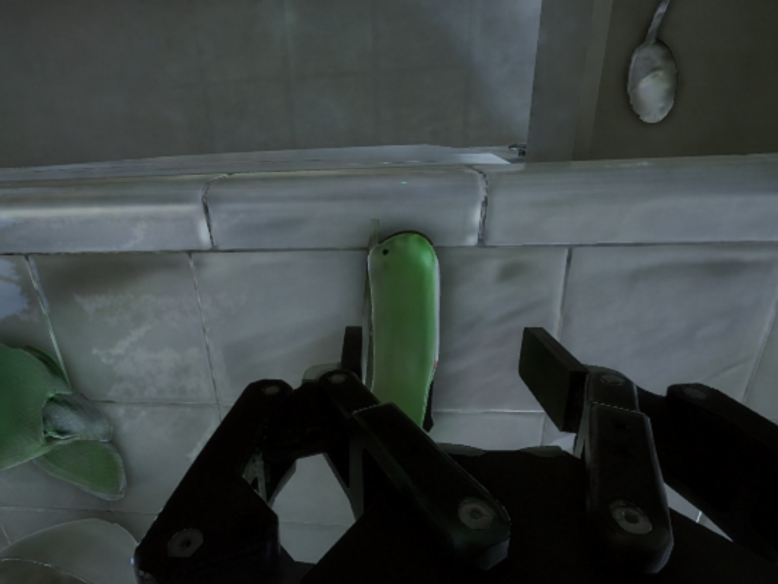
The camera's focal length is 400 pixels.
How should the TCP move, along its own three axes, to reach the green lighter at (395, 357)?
Left by 0.012 meters, then down by 0.037 meters, then forward by 0.057 meters
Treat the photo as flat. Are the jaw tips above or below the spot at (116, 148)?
Below
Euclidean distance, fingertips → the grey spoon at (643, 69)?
0.346 meters
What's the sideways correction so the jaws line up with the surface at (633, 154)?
Right by 0.214 meters
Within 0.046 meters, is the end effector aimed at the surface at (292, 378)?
No
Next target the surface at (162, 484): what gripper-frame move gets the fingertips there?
Left by 0.188 meters, then down by 0.174 meters, then forward by 0.094 meters
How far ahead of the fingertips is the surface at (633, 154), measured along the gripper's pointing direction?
0.243 meters
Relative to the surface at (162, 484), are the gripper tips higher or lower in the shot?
Higher
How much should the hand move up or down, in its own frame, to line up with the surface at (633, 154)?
Up by 0.075 meters
